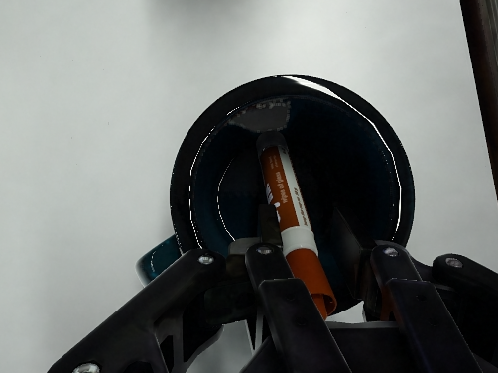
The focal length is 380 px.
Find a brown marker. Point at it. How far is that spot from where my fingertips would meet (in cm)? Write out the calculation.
Where the fingertips would meet: at (303, 227), depth ~ 17.1 cm
Brown marker: at (291, 211), depth ~ 17.3 cm
Ahead = object depth - fingertip depth = 17.3 - 17.1 = 0.2 cm
Right of the fingertips ~ -0.5 cm
Down from the fingertips ~ -0.6 cm
Total distance = sqrt(ahead**2 + right**2 + down**2) = sqrt(0.2**2 + (-0.5)**2 + (-0.6)**2) = 0.8 cm
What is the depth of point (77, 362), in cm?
7.8
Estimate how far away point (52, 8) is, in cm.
26.1
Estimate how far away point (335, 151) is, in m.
0.218
